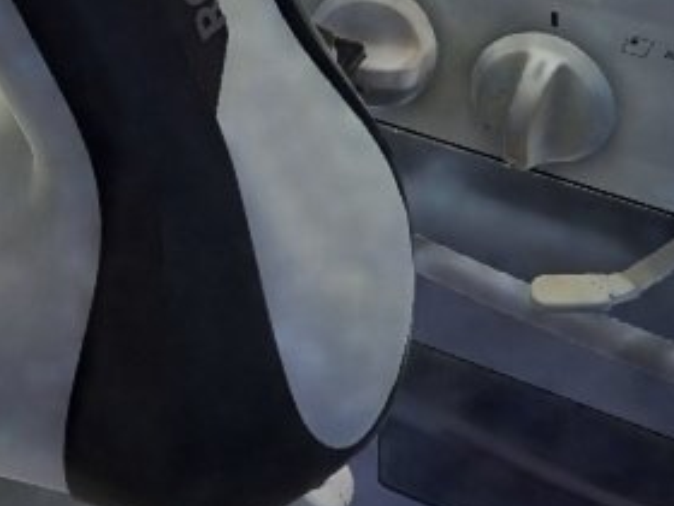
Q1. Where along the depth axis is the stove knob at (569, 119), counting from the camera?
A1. 0.573 meters

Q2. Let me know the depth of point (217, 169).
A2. 0.243 meters

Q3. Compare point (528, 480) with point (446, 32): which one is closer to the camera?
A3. point (446, 32)

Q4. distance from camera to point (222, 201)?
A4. 0.245 meters

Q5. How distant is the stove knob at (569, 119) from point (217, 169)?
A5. 0.349 meters

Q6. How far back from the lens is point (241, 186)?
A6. 0.251 meters

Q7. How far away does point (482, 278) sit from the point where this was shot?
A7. 0.622 meters

